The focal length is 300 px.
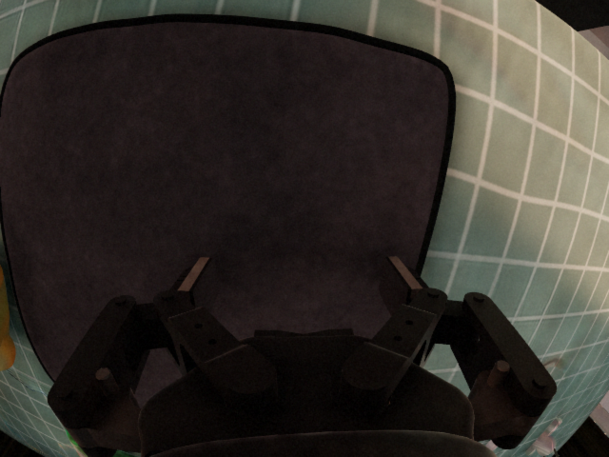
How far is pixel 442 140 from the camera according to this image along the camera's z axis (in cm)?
14.1

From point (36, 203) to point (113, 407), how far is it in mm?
159

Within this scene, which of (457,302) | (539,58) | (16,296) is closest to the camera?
(457,302)

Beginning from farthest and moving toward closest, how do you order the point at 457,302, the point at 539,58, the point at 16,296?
the point at 16,296 > the point at 539,58 > the point at 457,302

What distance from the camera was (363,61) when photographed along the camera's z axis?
0.127 meters

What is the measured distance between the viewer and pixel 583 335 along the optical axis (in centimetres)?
21.1

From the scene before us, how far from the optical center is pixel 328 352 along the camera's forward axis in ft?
0.258

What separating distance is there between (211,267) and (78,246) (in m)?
0.096

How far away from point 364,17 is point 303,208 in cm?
10.6

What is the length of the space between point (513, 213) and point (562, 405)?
0.361m

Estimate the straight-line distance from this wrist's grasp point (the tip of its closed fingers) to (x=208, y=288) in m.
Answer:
0.048

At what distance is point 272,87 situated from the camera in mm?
130

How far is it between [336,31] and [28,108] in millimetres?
190

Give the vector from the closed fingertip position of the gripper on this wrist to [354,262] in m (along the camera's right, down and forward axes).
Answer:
(0.030, -0.004, 0.004)

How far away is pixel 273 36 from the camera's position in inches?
4.80

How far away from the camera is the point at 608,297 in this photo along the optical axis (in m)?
0.198

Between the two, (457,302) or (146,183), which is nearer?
(457,302)

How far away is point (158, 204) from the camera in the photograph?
144 millimetres

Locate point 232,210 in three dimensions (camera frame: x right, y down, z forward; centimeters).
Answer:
(-3.6, -0.9, 14.7)

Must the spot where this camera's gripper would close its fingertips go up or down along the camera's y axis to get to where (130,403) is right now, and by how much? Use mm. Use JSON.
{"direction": "down", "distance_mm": 25}

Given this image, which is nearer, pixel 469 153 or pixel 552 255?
pixel 469 153

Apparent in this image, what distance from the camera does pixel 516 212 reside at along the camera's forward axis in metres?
0.161

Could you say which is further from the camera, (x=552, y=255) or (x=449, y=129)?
(x=552, y=255)

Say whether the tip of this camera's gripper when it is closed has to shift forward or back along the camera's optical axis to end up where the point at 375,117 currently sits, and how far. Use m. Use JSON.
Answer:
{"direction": "back", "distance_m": 0.019}

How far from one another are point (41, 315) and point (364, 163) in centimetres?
25.8

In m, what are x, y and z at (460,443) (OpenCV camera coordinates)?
(0.020, 0.028, 0.028)

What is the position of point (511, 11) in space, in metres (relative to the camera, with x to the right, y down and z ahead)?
(0.130, -0.136, 0.120)
